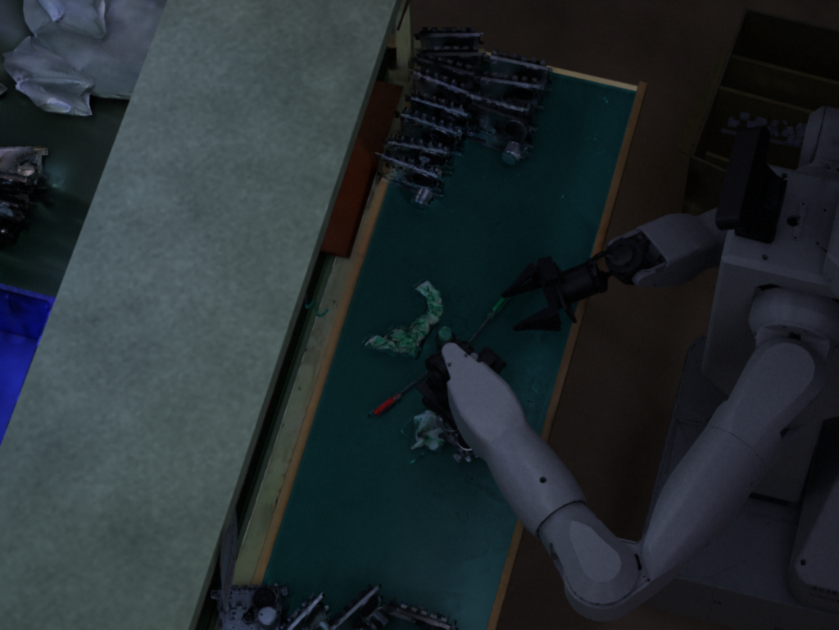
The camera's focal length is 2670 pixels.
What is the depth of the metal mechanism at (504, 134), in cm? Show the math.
True size: about 11.2 cm
Endpoints: (474, 124), (534, 144)
Apparent size = sqrt((534 - 474)^2 + (144 - 124)^2) = 63 px
Depth = focal length * true size / apparent size = 2670 * 11.2 / 63 = 474.7 cm
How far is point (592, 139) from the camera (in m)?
4.704
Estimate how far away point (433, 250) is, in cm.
461.3
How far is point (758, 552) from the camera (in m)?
4.885
